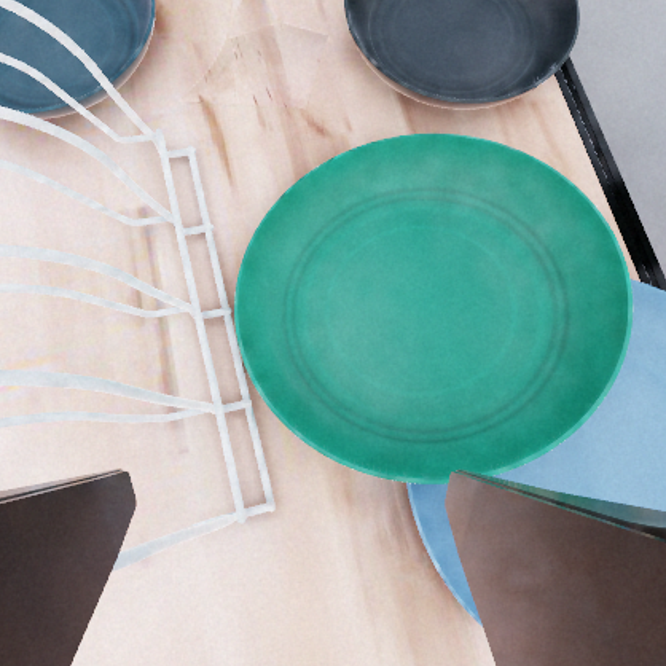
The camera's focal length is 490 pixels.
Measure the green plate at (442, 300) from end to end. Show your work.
Actual size ≈ 25.2 cm
Endpoints: (234, 309), (632, 309)
Size in pixels = 632 - 234 = 398 px
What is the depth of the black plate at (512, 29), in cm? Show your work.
Actual size ≈ 19.5 cm
Endpoints: (344, 12), (579, 12)
Size in pixels = 579 - 344 = 235 px
Depth = focal length × actual size / size in pixels = 490 × 19.5 / 235 = 40.7 cm
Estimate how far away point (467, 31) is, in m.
0.43
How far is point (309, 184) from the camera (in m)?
0.38
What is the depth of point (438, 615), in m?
0.32
